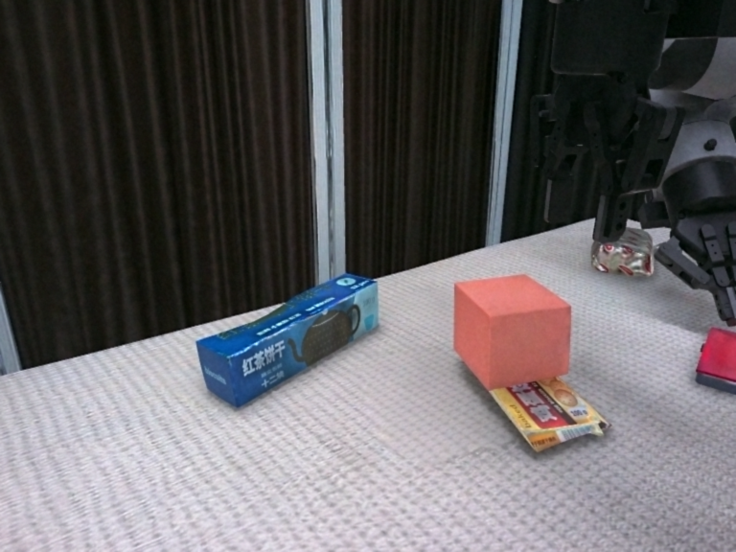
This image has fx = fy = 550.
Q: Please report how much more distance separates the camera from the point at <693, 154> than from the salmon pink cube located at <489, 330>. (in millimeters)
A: 159mm
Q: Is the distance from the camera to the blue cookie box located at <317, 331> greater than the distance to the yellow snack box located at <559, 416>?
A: yes
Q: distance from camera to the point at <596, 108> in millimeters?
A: 393mm
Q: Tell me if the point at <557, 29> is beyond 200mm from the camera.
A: yes
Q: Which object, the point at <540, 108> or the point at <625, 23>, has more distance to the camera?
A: the point at <540, 108>
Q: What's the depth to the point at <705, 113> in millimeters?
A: 606mm
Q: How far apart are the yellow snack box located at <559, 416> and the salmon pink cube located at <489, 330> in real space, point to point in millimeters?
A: 87mm
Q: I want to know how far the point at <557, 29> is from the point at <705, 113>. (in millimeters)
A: 317mm
